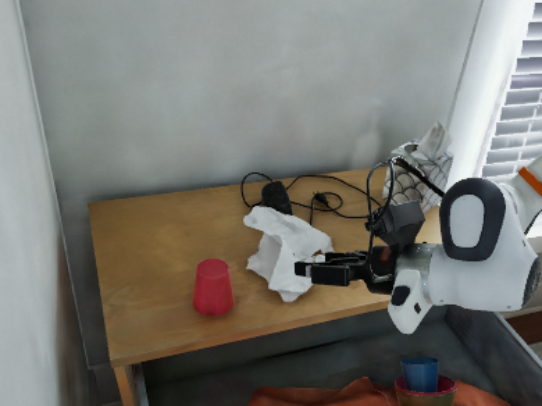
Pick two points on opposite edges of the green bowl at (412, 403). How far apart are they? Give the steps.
Physical size: about 10.3 cm
Opposite edges: (398, 401), (453, 402)
Apparent size = sqrt((453 - 398)^2 + (402 - 401)^2) = 55 px
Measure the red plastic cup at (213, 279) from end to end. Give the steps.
Physical size: about 10.2 cm
Opposite edges: (213, 258), (213, 315)
Apparent size = 315 - 258 = 57 px
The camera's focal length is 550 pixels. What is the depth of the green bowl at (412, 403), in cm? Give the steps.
Distance from the camera = focal length * physical size / apparent size = 550 * 10.3 / 55 = 103.0 cm
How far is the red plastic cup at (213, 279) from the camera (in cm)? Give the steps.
Distance from the camera = focal length * physical size / apparent size = 550 * 10.2 / 57 = 98.4 cm
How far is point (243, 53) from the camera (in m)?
1.210
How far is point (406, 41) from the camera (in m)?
1.308
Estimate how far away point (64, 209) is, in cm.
129.8
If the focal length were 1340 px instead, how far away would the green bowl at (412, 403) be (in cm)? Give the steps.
Distance from the camera = focal length * physical size / apparent size = 1340 * 10.3 / 55 = 250.9 cm
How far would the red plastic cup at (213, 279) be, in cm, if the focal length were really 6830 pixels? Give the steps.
Distance from the camera = focal length * physical size / apparent size = 6830 * 10.2 / 57 = 1222.2 cm
